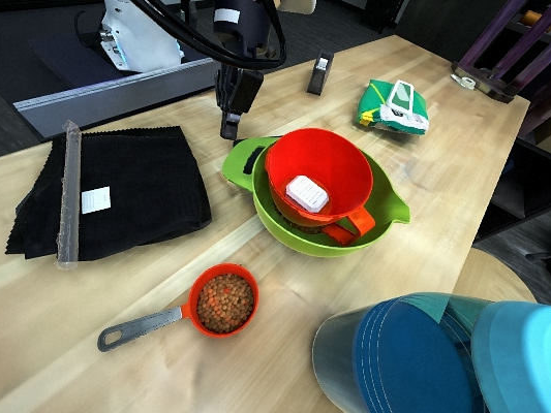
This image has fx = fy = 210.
how far is the large red cup at [341, 163] from the small red measuring cup at [226, 308] in real life
Use mm. -> about 251 mm
Depth estimate for the purple columned structure at [479, 76], please. Use mm. -> about 733 mm
Compute the norm of the vector from the purple columned structure at [479, 76] to the surface at [252, 329]. Use mm. -> about 1118 mm
Give me the difference in range between the large red cup at [341, 163] and the clear plastic tube at [66, 249], the first being farther. Use mm. -> about 97 mm
